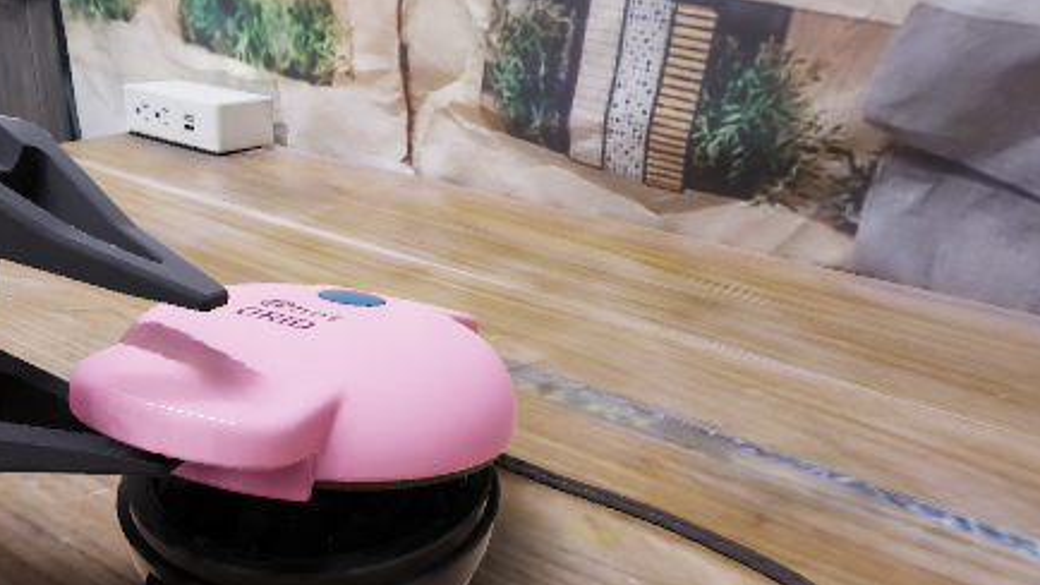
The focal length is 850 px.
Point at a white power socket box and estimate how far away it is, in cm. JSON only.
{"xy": [152, 113], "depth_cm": 81.6}
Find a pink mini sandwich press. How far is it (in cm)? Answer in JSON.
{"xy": [334, 502], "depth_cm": 24.8}
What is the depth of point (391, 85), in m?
0.710
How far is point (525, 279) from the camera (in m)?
0.524
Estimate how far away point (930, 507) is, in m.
0.322
